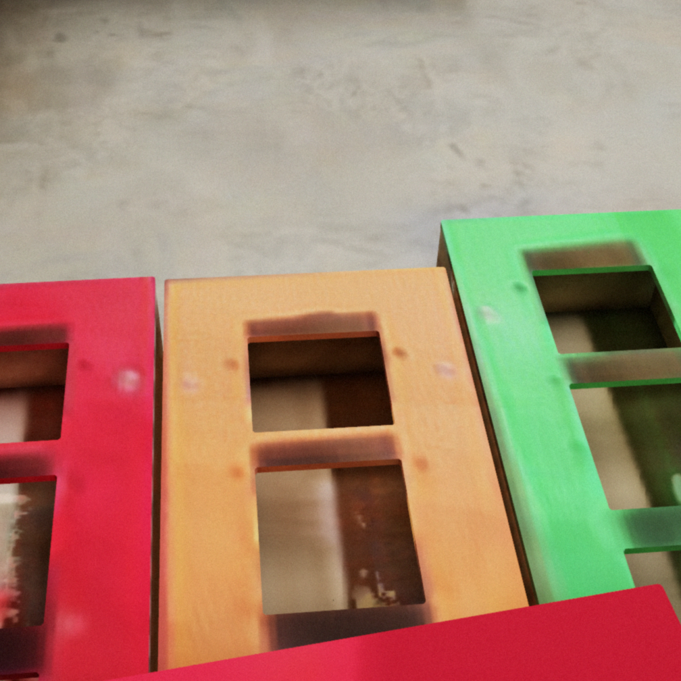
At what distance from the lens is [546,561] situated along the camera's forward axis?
0.847 ft

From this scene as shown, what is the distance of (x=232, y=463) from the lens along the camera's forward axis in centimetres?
27.6

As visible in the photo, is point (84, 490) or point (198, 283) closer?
point (84, 490)

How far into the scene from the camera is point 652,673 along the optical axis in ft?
0.645

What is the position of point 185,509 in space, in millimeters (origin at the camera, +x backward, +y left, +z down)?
(-266, 36, 40)

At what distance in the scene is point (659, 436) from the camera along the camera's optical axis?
1.063 feet

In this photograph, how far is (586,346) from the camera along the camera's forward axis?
349 millimetres

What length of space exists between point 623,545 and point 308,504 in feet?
0.279

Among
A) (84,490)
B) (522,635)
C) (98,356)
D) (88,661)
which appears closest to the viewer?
(522,635)

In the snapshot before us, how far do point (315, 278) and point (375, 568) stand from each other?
0.085m

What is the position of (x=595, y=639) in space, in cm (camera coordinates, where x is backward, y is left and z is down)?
(-20.1, -4.5, 5.3)

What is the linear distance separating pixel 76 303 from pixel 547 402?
13.1cm

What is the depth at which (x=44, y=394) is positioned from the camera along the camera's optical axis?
0.329 meters

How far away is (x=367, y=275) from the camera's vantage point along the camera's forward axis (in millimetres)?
326

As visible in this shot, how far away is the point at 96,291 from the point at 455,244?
0.105m

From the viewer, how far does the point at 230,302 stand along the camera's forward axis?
31.6cm

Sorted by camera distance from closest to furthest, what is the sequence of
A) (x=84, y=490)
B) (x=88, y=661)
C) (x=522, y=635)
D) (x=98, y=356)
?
(x=522, y=635) < (x=88, y=661) < (x=84, y=490) < (x=98, y=356)

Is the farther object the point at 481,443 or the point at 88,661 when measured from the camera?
the point at 481,443

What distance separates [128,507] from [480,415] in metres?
0.091

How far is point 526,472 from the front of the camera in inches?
10.88

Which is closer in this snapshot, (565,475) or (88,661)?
(88,661)

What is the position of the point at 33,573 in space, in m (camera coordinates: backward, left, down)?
(-0.286, 0.078, 0.059)

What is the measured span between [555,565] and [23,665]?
0.388ft
